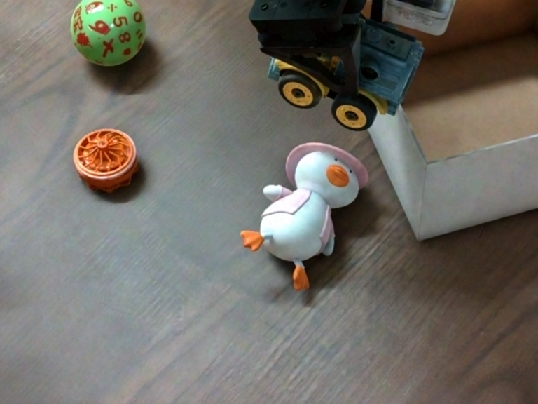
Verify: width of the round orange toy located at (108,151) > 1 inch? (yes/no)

yes

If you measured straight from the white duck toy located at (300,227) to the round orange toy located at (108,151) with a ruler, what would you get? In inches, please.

about 7.1 inches

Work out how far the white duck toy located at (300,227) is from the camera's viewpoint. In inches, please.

about 38.7 inches

